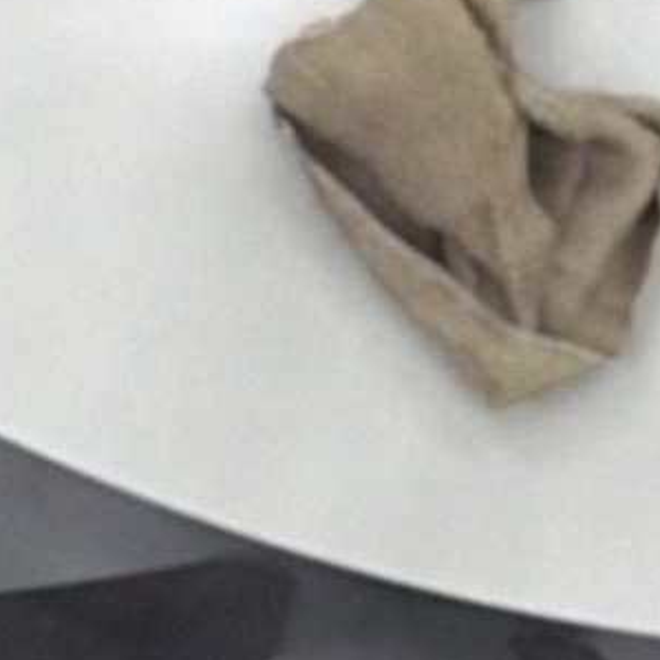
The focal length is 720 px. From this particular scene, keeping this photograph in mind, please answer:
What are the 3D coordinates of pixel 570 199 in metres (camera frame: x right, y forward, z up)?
(0.130, 0.371, 0.069)

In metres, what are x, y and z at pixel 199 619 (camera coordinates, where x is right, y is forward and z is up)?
(-0.146, 0.763, -0.327)

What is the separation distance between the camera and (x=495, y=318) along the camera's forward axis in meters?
0.365

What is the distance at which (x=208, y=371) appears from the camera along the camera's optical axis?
1.417ft

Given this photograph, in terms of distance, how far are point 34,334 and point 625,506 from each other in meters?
0.383

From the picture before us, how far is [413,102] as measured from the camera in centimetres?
37.4

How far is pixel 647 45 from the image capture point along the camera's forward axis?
42.4 centimetres

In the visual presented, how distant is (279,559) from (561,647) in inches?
18.80

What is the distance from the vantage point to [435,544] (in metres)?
0.384

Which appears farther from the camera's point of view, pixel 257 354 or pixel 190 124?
pixel 190 124

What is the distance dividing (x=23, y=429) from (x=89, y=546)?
89.1cm

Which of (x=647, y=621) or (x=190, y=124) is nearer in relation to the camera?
(x=647, y=621)

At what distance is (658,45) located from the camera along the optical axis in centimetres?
42.2

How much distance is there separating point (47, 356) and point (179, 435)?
110 mm

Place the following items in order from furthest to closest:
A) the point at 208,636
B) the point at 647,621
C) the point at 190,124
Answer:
the point at 208,636 → the point at 190,124 → the point at 647,621

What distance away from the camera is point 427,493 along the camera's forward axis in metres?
0.391

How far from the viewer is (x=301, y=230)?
17.37 inches

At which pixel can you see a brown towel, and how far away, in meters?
(438,213), 0.368 meters
